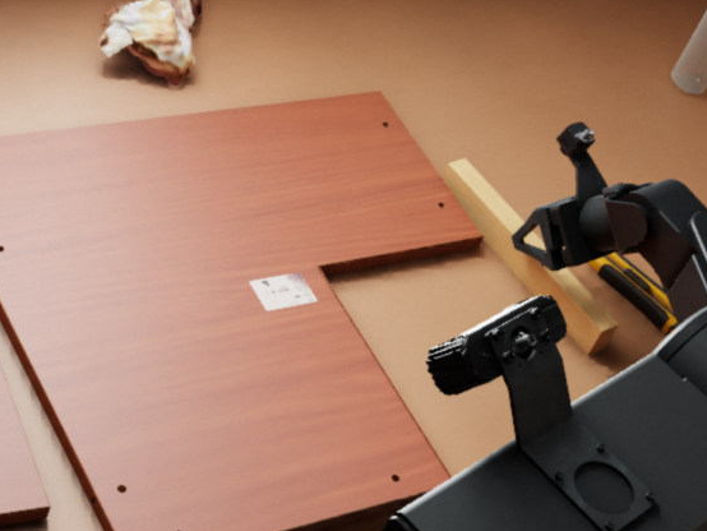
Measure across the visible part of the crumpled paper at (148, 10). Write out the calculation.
True size ≈ 9.8 cm
Edge pixels: (112, 6), (198, 17)
Size in pixels = √((198 − 112)² + (17 − 6)²) = 87 px
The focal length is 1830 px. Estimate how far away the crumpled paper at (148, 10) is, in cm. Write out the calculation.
Distance = focal length × true size / size in pixels = 1830 × 9.8 / 87 = 206.1 cm
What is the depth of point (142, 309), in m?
1.722
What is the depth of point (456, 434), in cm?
176.7
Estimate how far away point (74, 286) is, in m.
1.714
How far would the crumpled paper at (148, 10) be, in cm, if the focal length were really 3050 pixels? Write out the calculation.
Distance = focal length × true size / size in pixels = 3050 × 9.8 / 87 = 343.6 cm
